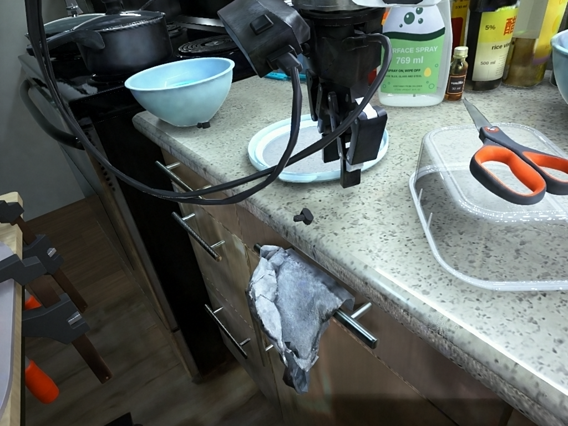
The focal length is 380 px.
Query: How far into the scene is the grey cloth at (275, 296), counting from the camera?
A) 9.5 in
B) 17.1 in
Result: B
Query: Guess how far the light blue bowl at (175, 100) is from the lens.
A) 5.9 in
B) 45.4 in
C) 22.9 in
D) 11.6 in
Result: C
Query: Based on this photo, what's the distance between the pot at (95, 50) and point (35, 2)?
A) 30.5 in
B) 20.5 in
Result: B
